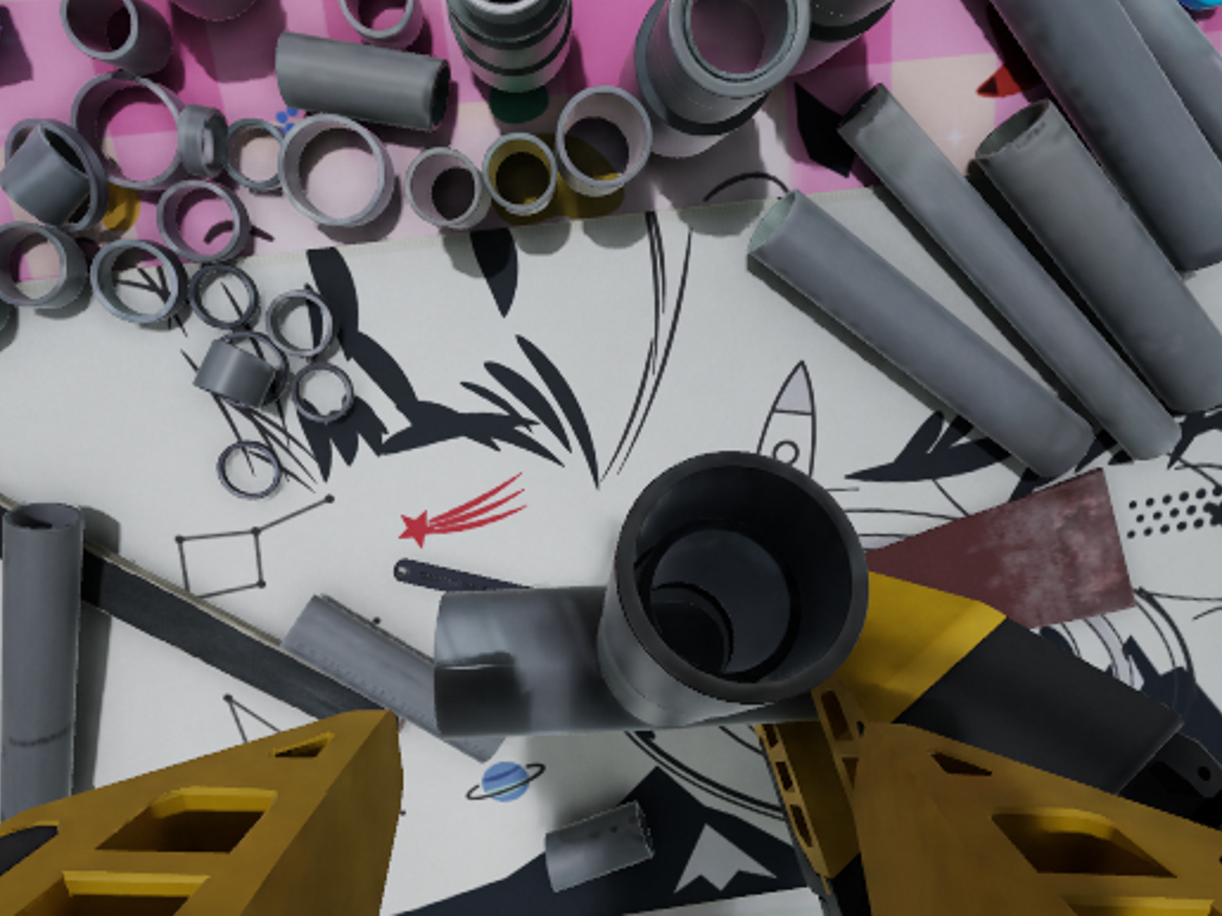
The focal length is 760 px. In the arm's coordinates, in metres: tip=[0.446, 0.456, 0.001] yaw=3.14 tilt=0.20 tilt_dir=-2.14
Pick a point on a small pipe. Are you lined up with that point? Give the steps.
Small pipe: at (155, 48)
Spot straight below the gripper: (607, 619)
Offset right in the image ≈ -0.127 m
Offset up in the image ≈ 0.113 m
Image right, in the arm's axes = (cos(yaw), sin(yaw)) = (cos(3.14), sin(3.14)) = (-1.000, 0.002)
Image up, in the arm's axes = (-sin(yaw), cos(yaw)) = (-0.002, -1.000)
Move = offset right × image right + offset up × image up = -0.127 × (-1.000, 0.002) + 0.113 × (-0.002, -1.000) = (0.127, -0.113) m
New position = tip + move = (0.446, 0.456) + (0.127, -0.113) = (0.573, 0.343) m
Distance to move = √(0.127² + (-0.113)²) = 0.170 m
Lined up (within 0.02 m)? 0.170 ≥ 0.02, so no
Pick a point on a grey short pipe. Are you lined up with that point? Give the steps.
Grey short pipe: at (620, 848)
Spot straight below the gripper: (607, 619)
Offset right in the image ≈ 0.019 m
Offset up in the image ≈ -0.177 m
Image right, in the arm's axes = (cos(yaw), sin(yaw)) = (cos(3.14), sin(3.14)) = (-1.000, 0.002)
Image up, in the arm's axes = (-sin(yaw), cos(yaw)) = (-0.002, -1.000)
Move = offset right × image right + offset up × image up = 0.019 × (-1.000, 0.002) + (-0.177) × (-0.002, -1.000) = (-0.019, 0.177) m
New position = tip + move = (0.446, 0.456) + (-0.019, 0.177) = (0.427, 0.633) m
Distance to move = √((-0.019)² + 0.177²) = 0.178 m
Lined up (within 0.02 m)? 0.178 ≥ 0.02, so no
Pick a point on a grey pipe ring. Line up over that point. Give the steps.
Grey pipe ring: at (290, 141)
Spot straight below the gripper: (607, 619)
Offset right in the image ≈ -0.088 m
Offset up in the image ≈ 0.087 m
Image right, in the arm's axes = (cos(yaw), sin(yaw)) = (cos(3.14), sin(3.14)) = (-1.000, 0.002)
Image up, in the arm's axes = (-sin(yaw), cos(yaw)) = (-0.002, -1.000)
Move = offset right × image right + offset up × image up = -0.088 × (-1.000, 0.002) + 0.087 × (-0.002, -1.000) = (0.088, -0.087) m
New position = tip + move = (0.446, 0.456) + (0.088, -0.087) = (0.534, 0.369) m
Distance to move = √(0.088² + (-0.087)²) = 0.124 m
Lined up already (within 0.02 m)? 0.124 ≥ 0.02, so no
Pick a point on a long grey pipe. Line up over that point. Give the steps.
Long grey pipe: at (855, 281)
Spot straight below the gripper: (607, 619)
Offset right in the image ≈ 0.092 m
Offset up in the image ≈ 0.047 m
Image right, in the arm's axes = (cos(yaw), sin(yaw)) = (cos(3.14), sin(3.14)) = (-1.000, 0.002)
Image up, in the arm's axes = (-sin(yaw), cos(yaw)) = (-0.002, -1.000)
Move = offset right × image right + offset up × image up = 0.092 × (-1.000, 0.002) + 0.047 × (-0.002, -1.000) = (-0.092, -0.047) m
New position = tip + move = (0.446, 0.456) + (-0.092, -0.047) = (0.354, 0.409) m
Distance to move = √((-0.092)² + (-0.047)²) = 0.103 m
Lined up already (within 0.02 m)? 0.103 ≥ 0.02, so no
